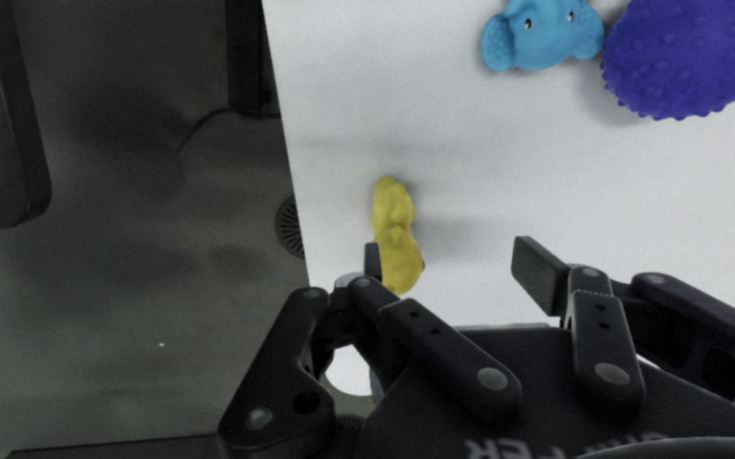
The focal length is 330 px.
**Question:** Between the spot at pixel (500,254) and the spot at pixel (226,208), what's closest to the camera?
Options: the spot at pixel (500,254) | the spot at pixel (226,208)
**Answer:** the spot at pixel (500,254)

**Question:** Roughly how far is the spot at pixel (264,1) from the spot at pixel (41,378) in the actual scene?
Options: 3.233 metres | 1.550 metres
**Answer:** 1.550 metres

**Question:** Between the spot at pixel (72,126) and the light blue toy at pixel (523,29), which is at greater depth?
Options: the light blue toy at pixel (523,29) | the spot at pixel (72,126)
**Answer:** the spot at pixel (72,126)

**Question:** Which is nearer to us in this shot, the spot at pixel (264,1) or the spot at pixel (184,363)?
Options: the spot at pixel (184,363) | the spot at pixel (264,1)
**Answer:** the spot at pixel (264,1)

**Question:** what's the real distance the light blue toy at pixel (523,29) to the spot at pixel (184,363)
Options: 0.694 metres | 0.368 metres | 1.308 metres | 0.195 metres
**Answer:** 1.308 metres

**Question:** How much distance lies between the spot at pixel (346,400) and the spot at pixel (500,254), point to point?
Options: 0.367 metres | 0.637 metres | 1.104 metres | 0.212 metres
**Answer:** 1.104 metres

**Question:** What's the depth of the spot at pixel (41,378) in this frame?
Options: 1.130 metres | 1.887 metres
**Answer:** 1.130 metres

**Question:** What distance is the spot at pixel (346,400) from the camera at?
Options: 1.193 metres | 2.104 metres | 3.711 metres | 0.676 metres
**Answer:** 1.193 metres

